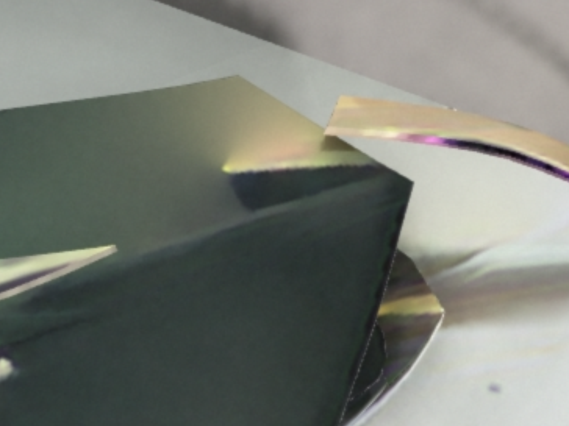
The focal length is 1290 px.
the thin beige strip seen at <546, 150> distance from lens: 0.17 m
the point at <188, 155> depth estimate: 0.16 m
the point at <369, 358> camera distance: 0.17 m
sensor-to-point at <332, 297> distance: 0.15 m
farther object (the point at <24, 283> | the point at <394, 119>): the point at <394, 119>
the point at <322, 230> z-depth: 0.16 m
